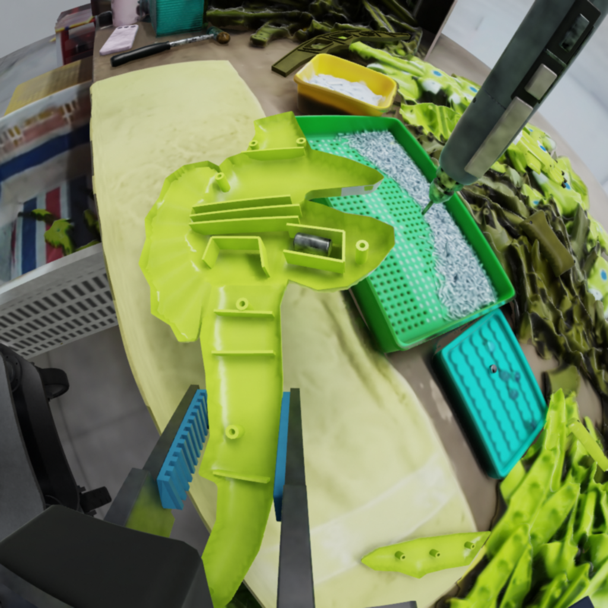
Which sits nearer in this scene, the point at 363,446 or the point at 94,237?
the point at 363,446

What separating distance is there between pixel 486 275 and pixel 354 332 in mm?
156

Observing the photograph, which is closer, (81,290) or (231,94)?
(231,94)

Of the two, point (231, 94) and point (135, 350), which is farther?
point (231, 94)

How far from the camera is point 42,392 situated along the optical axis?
503mm

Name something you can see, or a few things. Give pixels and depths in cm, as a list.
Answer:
- grey electric screwdriver [519,94]: 10.1 cm
- yellow box [317,65]: 33.9 cm
- pale pink slab [126,40]: 35.3 cm

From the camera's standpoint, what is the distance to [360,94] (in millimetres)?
353

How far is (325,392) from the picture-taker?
8.21 inches

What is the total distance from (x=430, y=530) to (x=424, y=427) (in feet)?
0.281

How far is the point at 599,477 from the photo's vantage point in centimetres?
20.7

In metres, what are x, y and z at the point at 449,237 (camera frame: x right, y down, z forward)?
(0.143, -0.065, 0.279)

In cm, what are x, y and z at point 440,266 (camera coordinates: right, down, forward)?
(12.6, -3.5, 26.7)

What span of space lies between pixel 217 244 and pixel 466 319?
0.189m

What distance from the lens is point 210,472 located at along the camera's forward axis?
0.359 feet

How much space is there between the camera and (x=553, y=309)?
273 millimetres

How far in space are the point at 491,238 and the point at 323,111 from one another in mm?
236

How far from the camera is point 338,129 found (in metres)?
0.304

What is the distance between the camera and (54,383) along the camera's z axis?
622 mm
